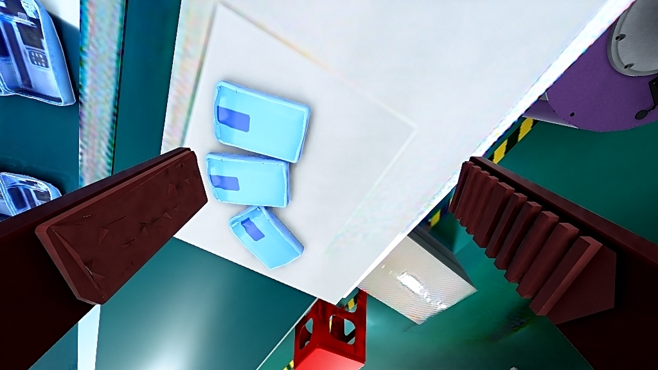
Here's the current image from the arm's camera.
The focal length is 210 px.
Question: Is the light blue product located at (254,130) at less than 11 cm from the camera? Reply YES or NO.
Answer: NO

